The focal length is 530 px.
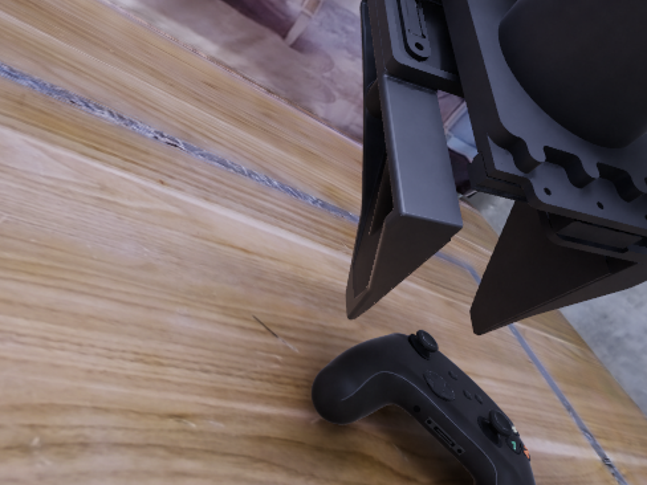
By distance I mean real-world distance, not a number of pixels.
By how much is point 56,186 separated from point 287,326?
0.551ft

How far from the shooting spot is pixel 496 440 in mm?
319

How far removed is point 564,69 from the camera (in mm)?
140

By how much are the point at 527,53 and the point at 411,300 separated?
0.383 m

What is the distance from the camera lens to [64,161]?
0.341 metres

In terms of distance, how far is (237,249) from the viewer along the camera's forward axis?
15.33 inches

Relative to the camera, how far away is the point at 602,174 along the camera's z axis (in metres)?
0.154

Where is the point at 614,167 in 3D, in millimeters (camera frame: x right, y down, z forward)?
(84, -22, 151)

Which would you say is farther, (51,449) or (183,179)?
(183,179)

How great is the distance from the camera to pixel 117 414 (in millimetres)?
234

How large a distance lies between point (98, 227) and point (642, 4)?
288 millimetres

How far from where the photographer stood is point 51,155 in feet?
1.103

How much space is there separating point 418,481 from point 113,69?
426 millimetres

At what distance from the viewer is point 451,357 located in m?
0.474

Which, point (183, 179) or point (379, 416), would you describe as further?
point (183, 179)

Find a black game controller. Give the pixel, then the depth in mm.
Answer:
(375,386), 305 mm

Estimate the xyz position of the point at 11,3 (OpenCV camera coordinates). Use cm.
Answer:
(-27.3, -21.0, 45.7)

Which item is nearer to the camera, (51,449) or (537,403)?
(51,449)
